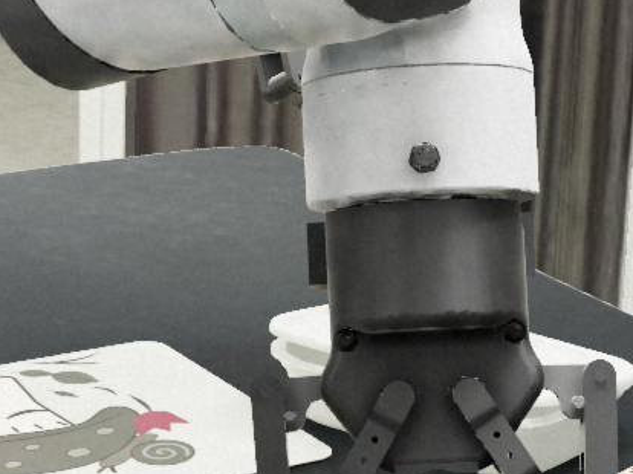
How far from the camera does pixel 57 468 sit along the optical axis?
144.2cm

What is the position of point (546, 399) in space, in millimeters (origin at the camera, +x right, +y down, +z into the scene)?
(119, 84, 1423)

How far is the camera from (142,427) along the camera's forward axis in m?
1.502

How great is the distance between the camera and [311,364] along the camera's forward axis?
149.8 cm

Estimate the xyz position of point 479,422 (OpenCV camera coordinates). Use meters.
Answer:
(0.061, 0.069, 1.024)

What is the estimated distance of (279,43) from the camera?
97.4cm

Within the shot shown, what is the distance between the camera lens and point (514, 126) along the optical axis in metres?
1.024

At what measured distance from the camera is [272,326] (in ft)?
4.959

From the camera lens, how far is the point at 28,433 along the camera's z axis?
1.487 m

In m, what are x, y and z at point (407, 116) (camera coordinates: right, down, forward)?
(0.033, -0.044, 1.009)

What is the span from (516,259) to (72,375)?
1.935ft

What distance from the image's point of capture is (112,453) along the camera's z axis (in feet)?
4.805

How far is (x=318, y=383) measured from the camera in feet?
3.412
